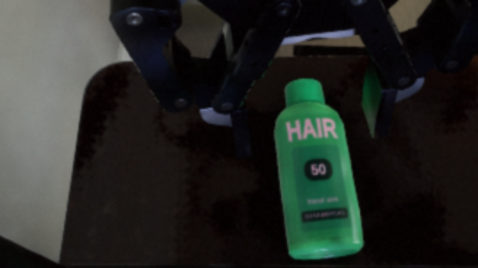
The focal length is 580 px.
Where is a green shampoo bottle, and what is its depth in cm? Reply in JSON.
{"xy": [305, 204], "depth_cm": 29.8}
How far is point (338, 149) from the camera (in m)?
0.313
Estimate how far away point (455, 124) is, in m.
0.340
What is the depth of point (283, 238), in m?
0.317
